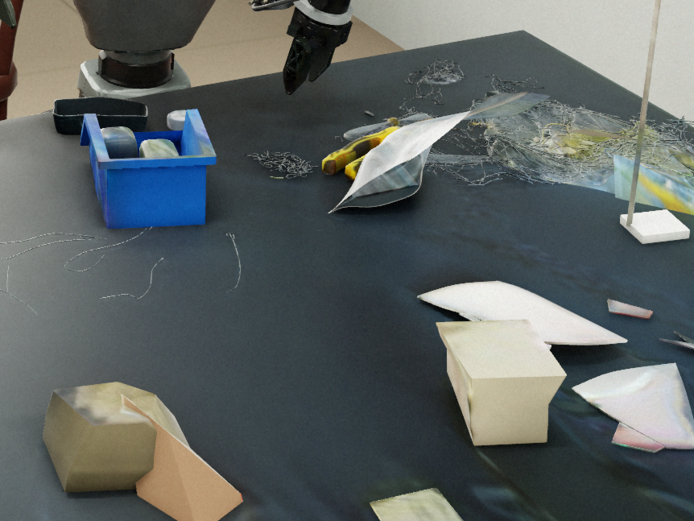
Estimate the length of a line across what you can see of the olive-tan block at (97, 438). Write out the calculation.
Physical size ≈ 12.2 cm
Opposite edges: (45, 445), (180, 428)
Size in pixels = √((180 - 45)² + (445 - 428)²) = 136 px
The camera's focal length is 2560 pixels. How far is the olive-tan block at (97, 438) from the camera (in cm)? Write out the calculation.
Depth = focal length · physical size / size in pixels = 2560 · 12.2 / 136 = 229.6 cm
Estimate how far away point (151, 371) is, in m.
2.450
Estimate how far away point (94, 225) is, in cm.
275.8
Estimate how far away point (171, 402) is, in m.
2.395
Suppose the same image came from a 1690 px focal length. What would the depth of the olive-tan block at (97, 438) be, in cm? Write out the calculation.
Depth = focal length · physical size / size in pixels = 1690 · 12.2 / 136 = 151.6 cm
